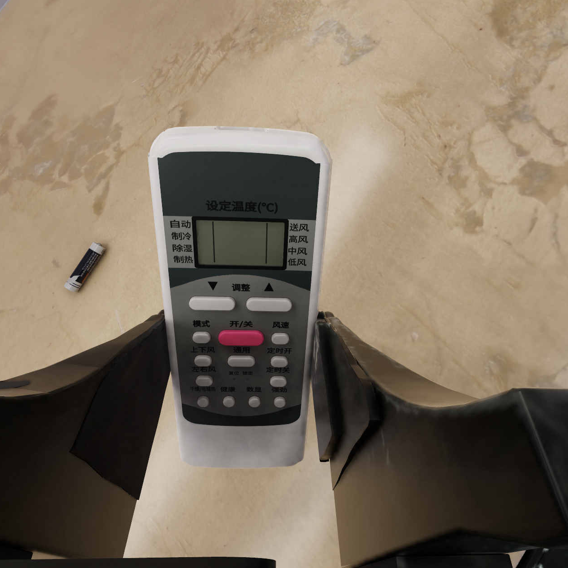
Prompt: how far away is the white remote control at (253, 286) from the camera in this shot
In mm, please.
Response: 126 millimeters

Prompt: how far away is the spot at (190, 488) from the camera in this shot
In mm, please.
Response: 245 millimeters

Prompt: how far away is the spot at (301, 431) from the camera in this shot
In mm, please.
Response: 156 millimeters

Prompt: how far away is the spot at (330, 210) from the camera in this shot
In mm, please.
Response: 273 millimeters

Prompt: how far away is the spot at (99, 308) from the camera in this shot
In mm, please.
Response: 306 millimeters

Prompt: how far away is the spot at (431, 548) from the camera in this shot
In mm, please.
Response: 60 millimeters

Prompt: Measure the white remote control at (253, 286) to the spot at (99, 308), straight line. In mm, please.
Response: 225 millimeters

